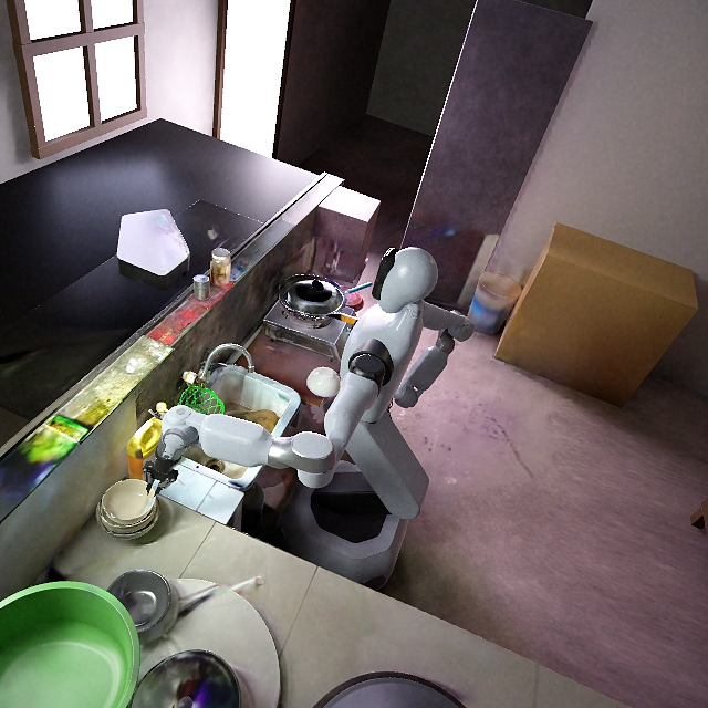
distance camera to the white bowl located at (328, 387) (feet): 7.3
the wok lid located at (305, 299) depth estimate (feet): 7.7
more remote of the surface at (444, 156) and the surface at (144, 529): surface at (444, 156)
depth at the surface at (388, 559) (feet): 7.3
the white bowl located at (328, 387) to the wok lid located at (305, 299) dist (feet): 1.3
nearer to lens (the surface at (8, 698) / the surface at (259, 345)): surface at (8, 698)
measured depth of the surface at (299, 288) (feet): 7.9
